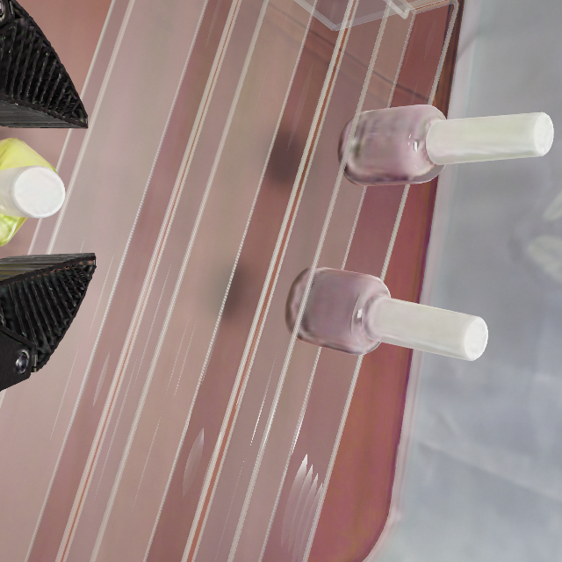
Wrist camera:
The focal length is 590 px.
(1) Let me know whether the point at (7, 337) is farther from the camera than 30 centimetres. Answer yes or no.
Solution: no
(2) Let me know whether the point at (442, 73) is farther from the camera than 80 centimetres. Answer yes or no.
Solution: no
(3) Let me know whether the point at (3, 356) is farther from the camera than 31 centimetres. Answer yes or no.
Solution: no
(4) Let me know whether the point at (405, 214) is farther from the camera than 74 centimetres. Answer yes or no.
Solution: no
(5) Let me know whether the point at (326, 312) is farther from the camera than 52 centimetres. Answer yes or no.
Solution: no
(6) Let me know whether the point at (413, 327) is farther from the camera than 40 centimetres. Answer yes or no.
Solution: no
